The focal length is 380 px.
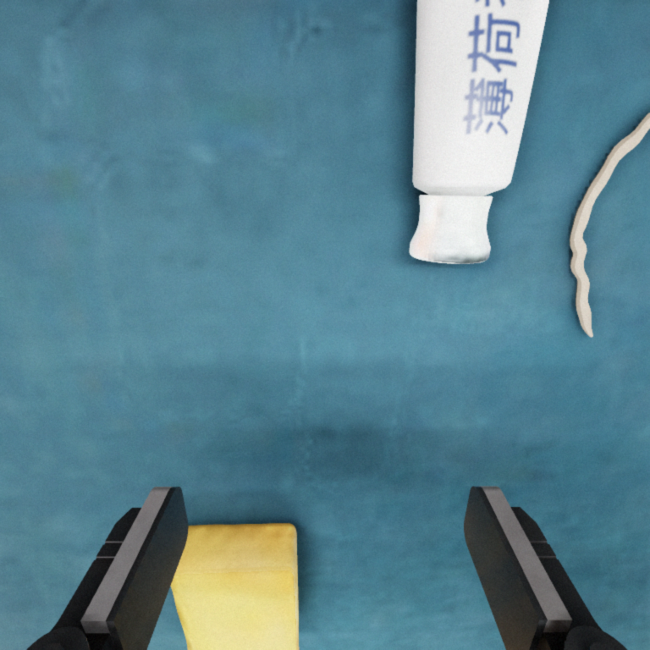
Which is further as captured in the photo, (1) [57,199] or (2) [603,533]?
(2) [603,533]

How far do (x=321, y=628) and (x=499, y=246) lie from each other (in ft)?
0.92

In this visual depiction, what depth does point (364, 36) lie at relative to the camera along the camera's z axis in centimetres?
13.6

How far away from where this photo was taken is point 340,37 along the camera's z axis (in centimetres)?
13.6

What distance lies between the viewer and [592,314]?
0.18 meters

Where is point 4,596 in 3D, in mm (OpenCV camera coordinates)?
(-215, 182, 254)

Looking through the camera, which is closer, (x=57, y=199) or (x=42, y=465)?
(x=57, y=199)

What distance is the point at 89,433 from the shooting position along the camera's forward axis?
0.667 feet

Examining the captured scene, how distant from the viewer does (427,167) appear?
0.421ft

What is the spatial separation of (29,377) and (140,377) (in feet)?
0.18

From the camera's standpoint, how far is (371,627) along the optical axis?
10.57 inches

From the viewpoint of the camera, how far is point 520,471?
21.4 centimetres

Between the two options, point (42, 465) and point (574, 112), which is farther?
point (42, 465)

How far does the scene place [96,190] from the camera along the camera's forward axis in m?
0.16

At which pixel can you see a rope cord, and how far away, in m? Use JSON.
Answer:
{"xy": [635, 136], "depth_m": 0.144}

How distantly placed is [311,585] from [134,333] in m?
0.20

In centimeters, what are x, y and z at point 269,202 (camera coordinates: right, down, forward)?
(-2.3, -5.1, 15.8)

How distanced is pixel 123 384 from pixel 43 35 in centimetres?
14.5
